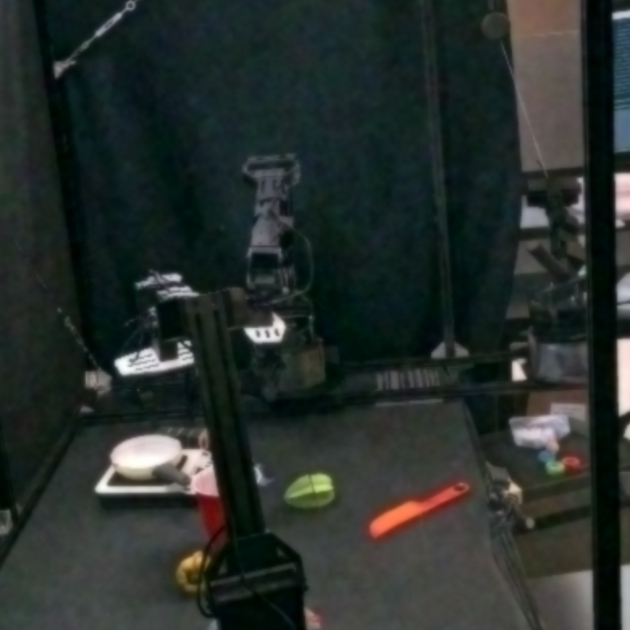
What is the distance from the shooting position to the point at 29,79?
6.106 ft

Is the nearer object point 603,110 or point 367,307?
point 603,110

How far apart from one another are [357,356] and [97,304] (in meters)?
0.565

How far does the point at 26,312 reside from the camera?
1.745 meters

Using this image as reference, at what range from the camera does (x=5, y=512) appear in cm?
153.7

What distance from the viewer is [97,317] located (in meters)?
2.103

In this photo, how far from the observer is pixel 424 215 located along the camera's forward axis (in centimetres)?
203.9

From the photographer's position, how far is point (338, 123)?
1.983 m

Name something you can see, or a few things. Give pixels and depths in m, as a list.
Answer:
- red knife [391,520]: 1.502 m

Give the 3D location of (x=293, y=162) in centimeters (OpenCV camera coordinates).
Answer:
(-3.9, -27.5, 180.0)

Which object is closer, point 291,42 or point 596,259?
point 596,259

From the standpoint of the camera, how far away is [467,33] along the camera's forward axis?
1.952 m

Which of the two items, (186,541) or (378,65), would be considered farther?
(378,65)

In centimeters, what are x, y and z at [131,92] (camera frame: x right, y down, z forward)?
(-36.1, -43.8, 195.3)

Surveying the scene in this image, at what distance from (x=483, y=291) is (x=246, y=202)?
0.532 metres

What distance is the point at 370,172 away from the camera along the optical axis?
2005 millimetres

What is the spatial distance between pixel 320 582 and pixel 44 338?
75.8cm

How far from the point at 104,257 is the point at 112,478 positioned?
22.77 inches
